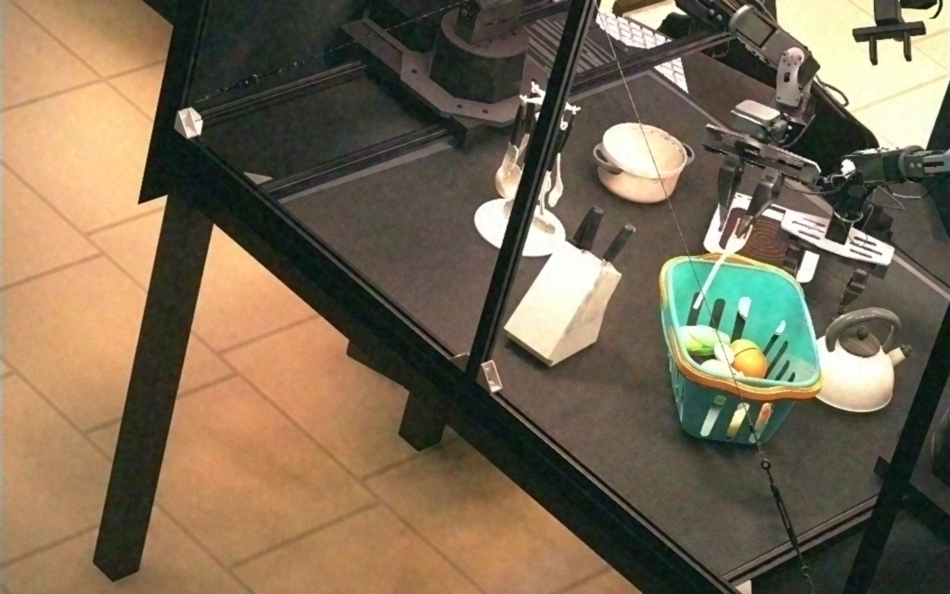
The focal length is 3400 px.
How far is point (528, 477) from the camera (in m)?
4.196
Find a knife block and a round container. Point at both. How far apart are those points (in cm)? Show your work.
Knife block: pixel (553, 337), depth: about 424.6 cm
Round container: pixel (629, 150), depth: about 468.0 cm
Offset in the image plane: about 27.6 cm
Depth offset = 468.0 - 424.6 = 43.4 cm
Total distance = sqrt(offset in the image plane^2 + depth offset^2) = sqrt(27.6^2 + 43.4^2) = 51.4 cm
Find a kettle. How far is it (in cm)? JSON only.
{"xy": [853, 344], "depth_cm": 431.8}
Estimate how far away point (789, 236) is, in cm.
436.9
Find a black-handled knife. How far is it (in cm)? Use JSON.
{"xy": [613, 247], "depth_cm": 422.6}
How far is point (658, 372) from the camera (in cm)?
431.4
